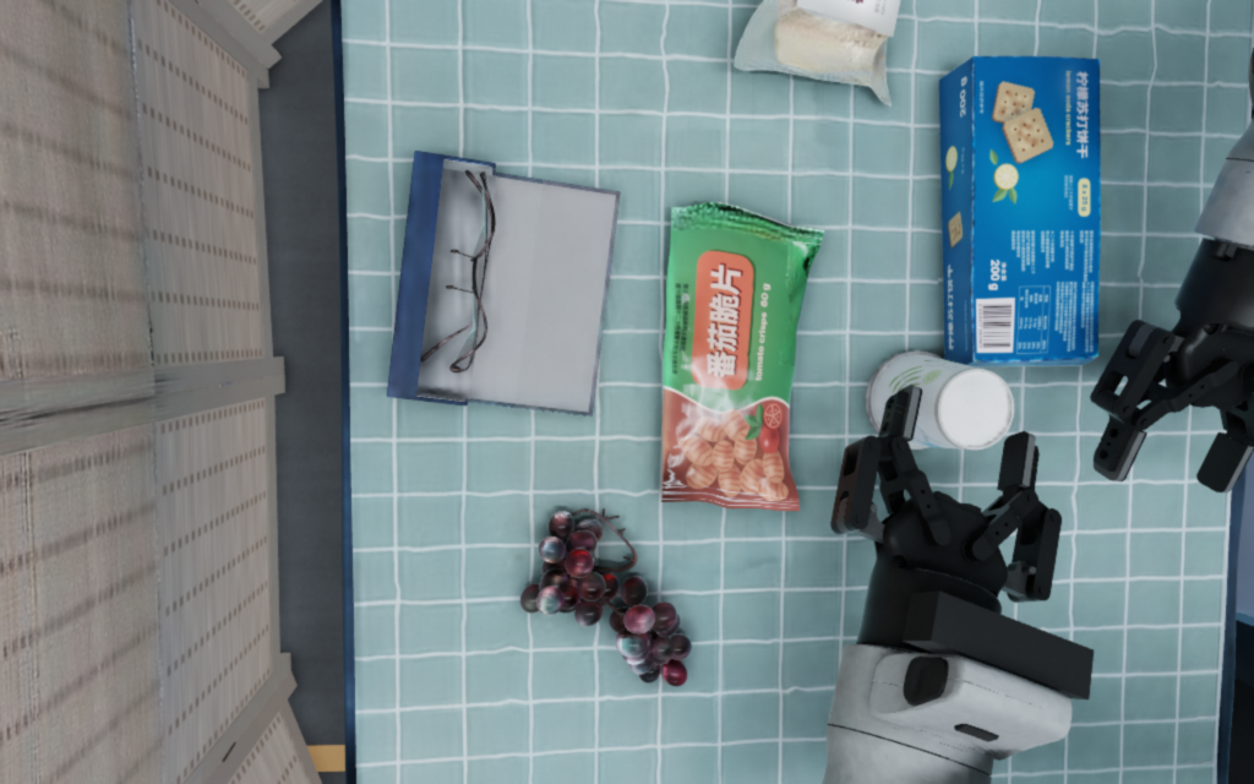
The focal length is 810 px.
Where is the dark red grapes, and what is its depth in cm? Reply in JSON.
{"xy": [643, 636], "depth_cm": 54.0}
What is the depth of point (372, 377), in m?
0.556
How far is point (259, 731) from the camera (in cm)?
113.6
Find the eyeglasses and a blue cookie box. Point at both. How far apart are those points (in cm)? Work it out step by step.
Eyeglasses: at (463, 363), depth ~ 55.7 cm
Blue cookie box: at (1003, 277), depth ~ 55.6 cm
Difference across the image ~ 37.6 cm
Depth difference = 55.7 - 55.6 = 0.1 cm
Straight-line distance = sqrt(difference across the image**2 + depth difference**2) = sqrt(37.6**2 + 0.1**2) = 37.6 cm
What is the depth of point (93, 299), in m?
0.749
